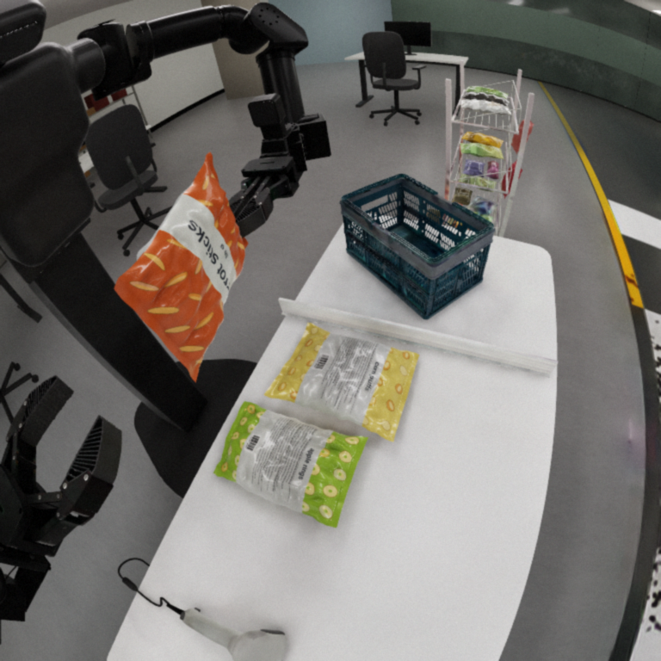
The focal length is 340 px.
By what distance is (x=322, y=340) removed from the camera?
2.130 feet

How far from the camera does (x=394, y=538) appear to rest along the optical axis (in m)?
0.458

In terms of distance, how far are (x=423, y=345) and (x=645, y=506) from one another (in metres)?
1.402

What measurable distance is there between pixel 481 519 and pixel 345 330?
0.456 meters

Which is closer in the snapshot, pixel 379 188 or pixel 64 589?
pixel 379 188

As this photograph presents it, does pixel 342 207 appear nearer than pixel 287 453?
No

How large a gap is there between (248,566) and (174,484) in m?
0.683

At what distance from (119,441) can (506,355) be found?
629mm

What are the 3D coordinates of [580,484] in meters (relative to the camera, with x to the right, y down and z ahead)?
(1.025, 0.630, 1.036)

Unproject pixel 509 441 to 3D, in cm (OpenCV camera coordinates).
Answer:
(31.6, 19.5, 52.5)

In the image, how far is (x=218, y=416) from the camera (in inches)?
44.67

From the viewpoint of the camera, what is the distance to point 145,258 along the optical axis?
0.860 feet

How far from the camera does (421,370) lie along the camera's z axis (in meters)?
0.638

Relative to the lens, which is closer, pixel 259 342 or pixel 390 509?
pixel 390 509

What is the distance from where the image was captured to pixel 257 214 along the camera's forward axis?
0.432 meters

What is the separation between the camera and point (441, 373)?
627 millimetres

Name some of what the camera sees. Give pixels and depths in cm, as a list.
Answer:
- green silver snack bag (263, 441): 51.7 cm
- white divider strip (468, 351): 63.1 cm
- light grey barcode scanner (254, 643): 31.8 cm
- dark teal crate (404, 250): 63.5 cm
- yellow silver snack bag (347, 365): 58.9 cm
- orange snack bag (189, 244): 30.4 cm

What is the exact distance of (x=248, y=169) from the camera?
0.488 m
